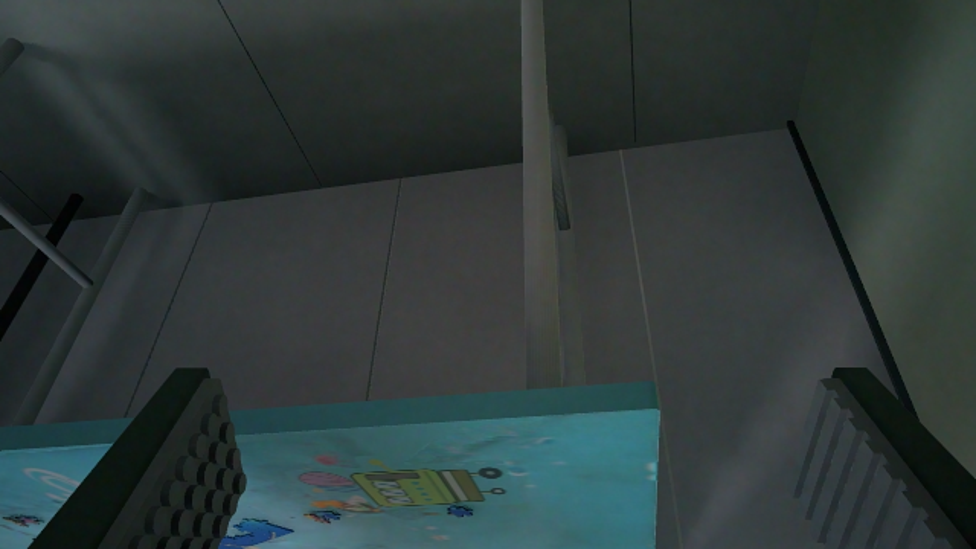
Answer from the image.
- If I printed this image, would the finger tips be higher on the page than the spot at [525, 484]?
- yes
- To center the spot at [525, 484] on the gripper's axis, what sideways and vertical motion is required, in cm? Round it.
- right: 2 centimetres, down: 28 centimetres
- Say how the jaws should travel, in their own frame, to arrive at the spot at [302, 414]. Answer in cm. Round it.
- left: 12 centimetres, down: 20 centimetres, forward: 23 centimetres
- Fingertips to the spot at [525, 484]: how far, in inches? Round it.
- ~15 inches
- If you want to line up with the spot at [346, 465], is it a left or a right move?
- left
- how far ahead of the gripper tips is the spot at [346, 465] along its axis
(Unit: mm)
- ~237 millimetres
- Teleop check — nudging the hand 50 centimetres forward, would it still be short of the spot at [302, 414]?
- no
